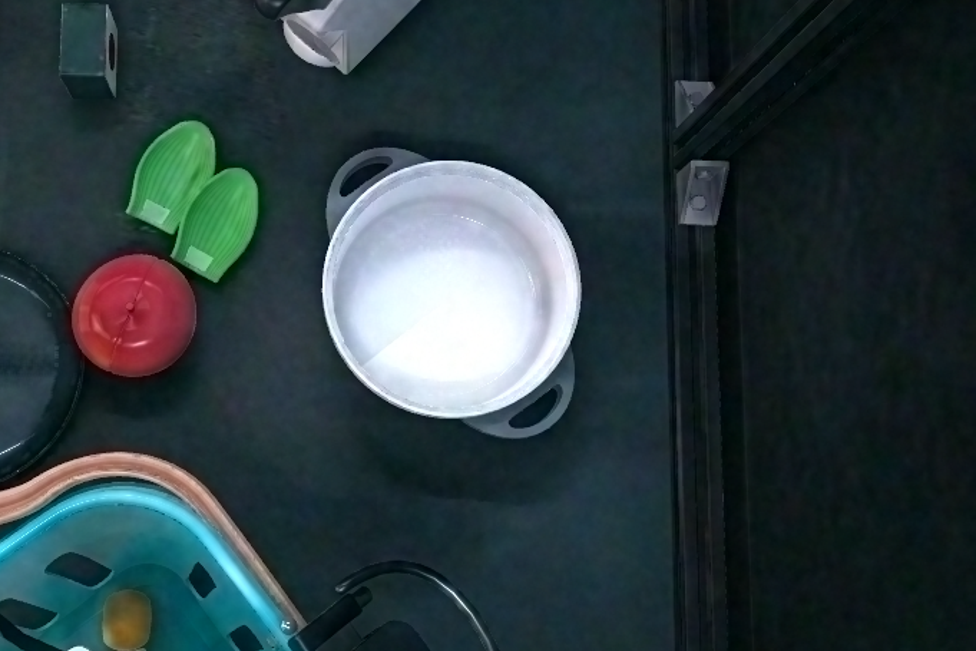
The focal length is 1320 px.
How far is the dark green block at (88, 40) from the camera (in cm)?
67.4
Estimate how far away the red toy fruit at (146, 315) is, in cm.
59.0
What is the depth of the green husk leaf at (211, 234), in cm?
64.8
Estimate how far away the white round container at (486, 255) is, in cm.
60.1
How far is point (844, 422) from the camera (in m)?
0.496
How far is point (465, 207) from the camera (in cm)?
65.1
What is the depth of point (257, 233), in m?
0.646
